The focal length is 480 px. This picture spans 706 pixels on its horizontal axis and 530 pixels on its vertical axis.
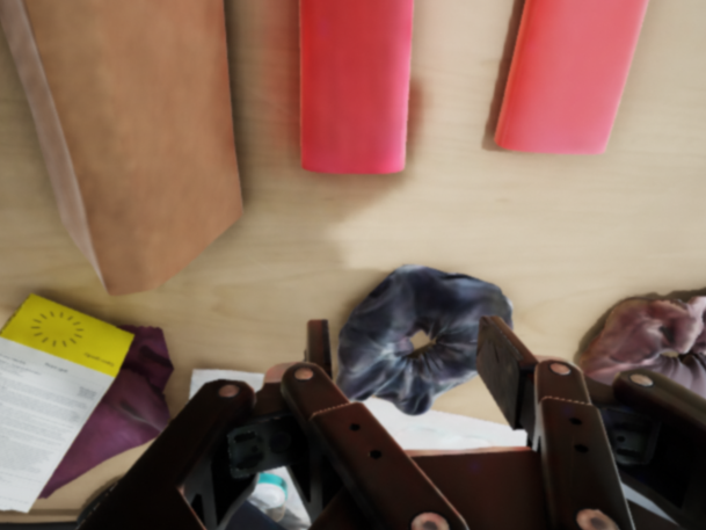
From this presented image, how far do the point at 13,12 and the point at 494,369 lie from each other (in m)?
0.179

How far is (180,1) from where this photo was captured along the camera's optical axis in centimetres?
14.4

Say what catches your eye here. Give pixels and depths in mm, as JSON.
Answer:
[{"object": "red case", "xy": [370, 52], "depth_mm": 161}, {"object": "dark cord", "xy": [57, 525], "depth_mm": 322}, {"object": "dark scrunchie", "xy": [366, 345], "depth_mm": 245}, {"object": "brown triangular prism", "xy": [128, 130], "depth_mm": 139}]

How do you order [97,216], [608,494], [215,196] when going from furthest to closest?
[215,196]
[97,216]
[608,494]

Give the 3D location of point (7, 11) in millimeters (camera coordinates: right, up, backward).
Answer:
(-104, 77, -143)

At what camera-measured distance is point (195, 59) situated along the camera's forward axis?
15.7 centimetres

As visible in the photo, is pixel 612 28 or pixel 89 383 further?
pixel 89 383

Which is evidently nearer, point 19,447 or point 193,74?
point 193,74

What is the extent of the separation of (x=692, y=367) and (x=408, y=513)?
0.885ft

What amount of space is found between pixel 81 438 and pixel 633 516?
30.6cm

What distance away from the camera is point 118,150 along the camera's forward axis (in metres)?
0.139

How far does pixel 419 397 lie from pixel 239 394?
16.9 centimetres

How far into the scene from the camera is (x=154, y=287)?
0.546 ft

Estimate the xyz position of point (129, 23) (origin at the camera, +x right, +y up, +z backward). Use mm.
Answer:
(-61, 66, -130)

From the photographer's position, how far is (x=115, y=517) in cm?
7.8

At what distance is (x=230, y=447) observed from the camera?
112 millimetres

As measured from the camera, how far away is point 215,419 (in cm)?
10.4

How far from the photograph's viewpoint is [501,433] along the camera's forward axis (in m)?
0.312
